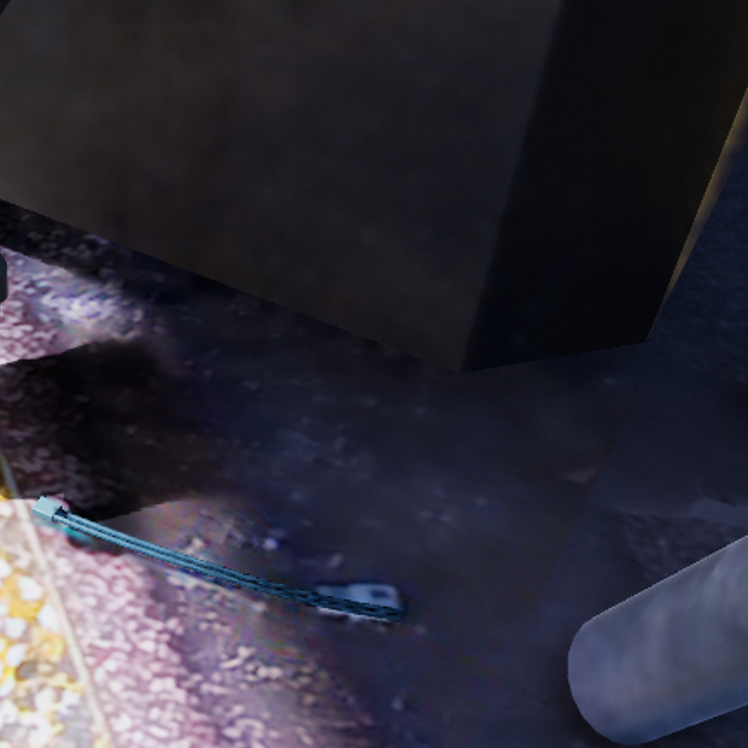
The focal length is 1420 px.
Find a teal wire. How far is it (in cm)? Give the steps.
Location: (308, 598)
Edge pixels: (33, 507), (398, 621)
Span in the image = sqrt((398 - 33)**2 + (621 - 507)**2) = 382 px
Real span ~ 15.4 cm
Distance from the camera = focal length * real span / span in the image = 1420 * 15.4 / 382 = 57.2 cm
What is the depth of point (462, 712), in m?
0.53
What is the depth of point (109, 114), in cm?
58.5
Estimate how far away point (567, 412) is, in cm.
64.3
